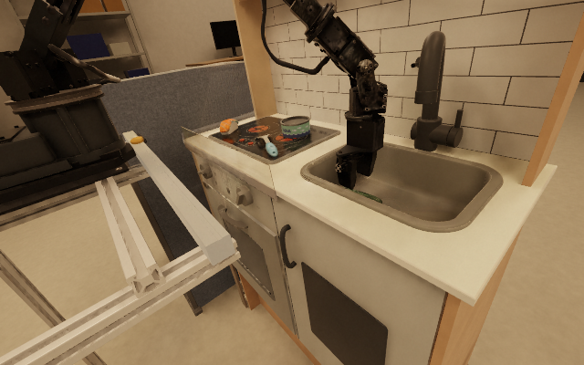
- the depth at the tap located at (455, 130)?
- ~38.3 centimetres.
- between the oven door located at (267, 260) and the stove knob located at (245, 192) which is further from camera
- The oven door.
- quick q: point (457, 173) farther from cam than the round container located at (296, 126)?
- No.
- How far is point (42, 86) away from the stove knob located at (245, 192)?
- ~29.5 centimetres.
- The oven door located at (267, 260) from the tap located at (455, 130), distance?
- ~41.7 centimetres.
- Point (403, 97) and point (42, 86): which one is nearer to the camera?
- Point (42, 86).
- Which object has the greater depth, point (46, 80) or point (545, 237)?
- Point (545, 237).
